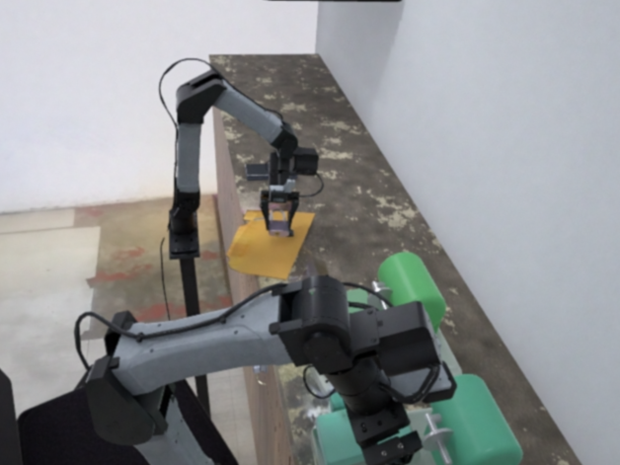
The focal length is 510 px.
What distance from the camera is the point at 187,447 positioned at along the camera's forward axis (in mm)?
650

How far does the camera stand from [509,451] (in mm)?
774

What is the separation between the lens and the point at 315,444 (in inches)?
35.44

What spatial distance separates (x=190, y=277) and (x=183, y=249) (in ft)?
0.604

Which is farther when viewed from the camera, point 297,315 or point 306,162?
point 306,162

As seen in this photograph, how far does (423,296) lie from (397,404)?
43.8 cm

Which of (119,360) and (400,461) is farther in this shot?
(400,461)

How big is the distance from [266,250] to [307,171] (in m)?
0.243

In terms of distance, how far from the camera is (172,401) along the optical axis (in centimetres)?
62.5

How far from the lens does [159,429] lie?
57.6 cm

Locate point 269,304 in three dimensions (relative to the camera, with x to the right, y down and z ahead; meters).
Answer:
(-0.041, 0.072, 0.507)

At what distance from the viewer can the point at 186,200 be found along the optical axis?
1.323 metres

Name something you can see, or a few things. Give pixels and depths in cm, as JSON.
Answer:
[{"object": "yellow board", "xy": [248, 243], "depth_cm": 141.6}]

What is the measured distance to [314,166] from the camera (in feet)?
4.480

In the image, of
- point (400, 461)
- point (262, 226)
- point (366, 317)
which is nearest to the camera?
point (366, 317)

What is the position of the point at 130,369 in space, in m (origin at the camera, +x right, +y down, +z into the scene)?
(-0.180, 0.138, 0.511)

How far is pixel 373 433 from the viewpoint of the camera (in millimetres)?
569

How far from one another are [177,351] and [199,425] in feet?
3.241
